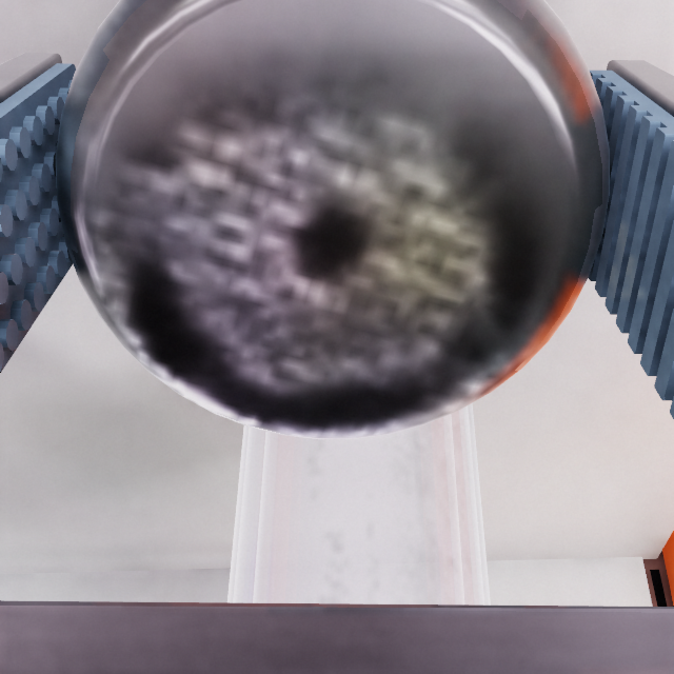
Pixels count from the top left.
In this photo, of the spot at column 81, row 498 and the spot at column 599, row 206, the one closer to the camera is the spot at column 599, row 206.
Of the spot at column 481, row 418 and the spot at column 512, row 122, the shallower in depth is the spot at column 512, row 122.
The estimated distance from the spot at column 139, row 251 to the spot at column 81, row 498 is 9.2 inches.
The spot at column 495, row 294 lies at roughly 3.6 inches from the camera.
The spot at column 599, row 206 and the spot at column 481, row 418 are 6.4 inches apart.
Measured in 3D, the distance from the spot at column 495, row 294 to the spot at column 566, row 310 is 0.4 inches.
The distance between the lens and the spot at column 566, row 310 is 3.8 inches.
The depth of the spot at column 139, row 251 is 3.5 inches.
